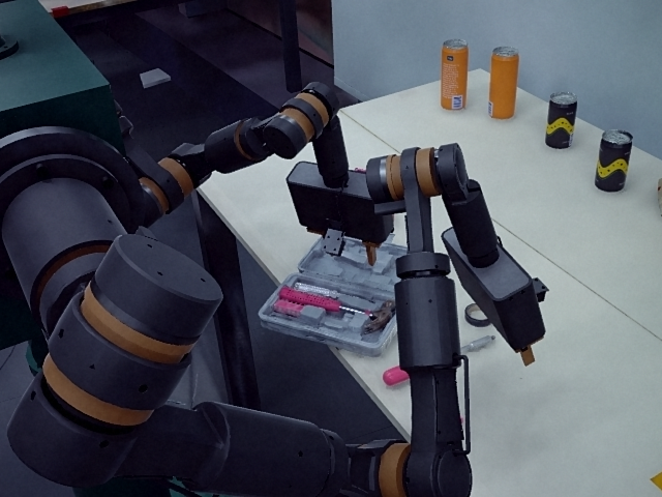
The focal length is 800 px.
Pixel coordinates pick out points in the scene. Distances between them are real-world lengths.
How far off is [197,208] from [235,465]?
1078mm

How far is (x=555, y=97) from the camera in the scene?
154.5 cm

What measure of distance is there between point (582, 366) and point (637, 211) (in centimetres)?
42.2

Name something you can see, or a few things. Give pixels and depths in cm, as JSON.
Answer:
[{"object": "pink hammer", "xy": [289, 293], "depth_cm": 121.4}, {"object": "black can", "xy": [612, 140], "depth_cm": 139.5}]

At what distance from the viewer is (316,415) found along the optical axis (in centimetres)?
203.8

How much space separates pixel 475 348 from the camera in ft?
3.679

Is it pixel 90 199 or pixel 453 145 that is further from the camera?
pixel 453 145

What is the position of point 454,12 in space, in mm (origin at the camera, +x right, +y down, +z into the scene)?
(313, -595, 2013)

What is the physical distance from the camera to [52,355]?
0.533 m

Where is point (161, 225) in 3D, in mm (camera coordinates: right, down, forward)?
(-600, -83, 2825)

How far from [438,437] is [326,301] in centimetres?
46.8

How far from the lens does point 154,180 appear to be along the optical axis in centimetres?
115.5

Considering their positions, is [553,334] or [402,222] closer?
[553,334]

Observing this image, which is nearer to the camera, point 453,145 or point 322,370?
point 453,145

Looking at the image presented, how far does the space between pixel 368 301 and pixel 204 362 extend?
114.1 centimetres

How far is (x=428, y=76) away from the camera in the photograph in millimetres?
2196

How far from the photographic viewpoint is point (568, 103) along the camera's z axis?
151.9 centimetres

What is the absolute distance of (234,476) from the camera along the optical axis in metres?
0.634
